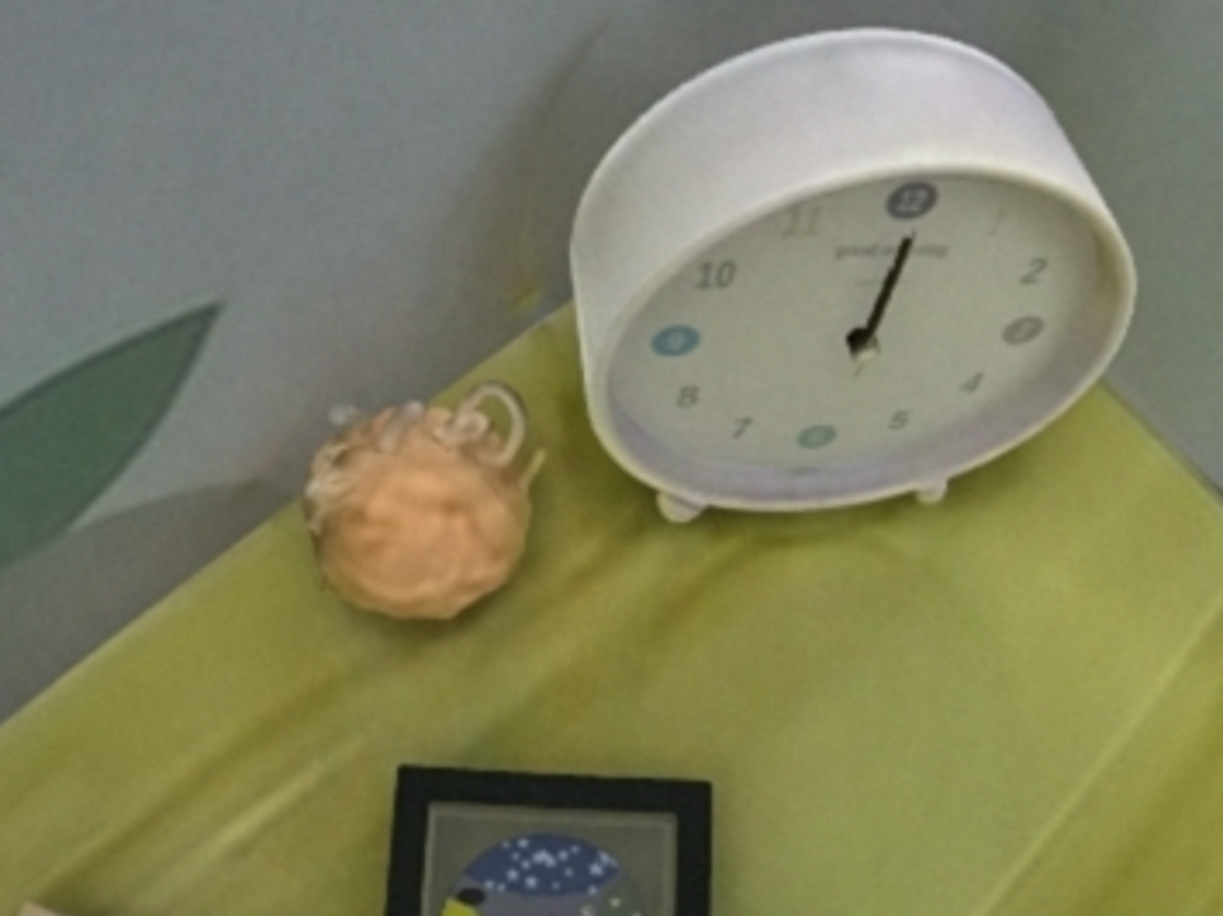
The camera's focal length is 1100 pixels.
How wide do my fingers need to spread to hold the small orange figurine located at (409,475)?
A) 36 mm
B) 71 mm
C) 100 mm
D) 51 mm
D
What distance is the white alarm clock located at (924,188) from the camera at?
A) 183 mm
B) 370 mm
A
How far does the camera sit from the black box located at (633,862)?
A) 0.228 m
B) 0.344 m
A
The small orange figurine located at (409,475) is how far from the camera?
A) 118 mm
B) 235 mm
B
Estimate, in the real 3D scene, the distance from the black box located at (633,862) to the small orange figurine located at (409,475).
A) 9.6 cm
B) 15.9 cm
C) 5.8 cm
A
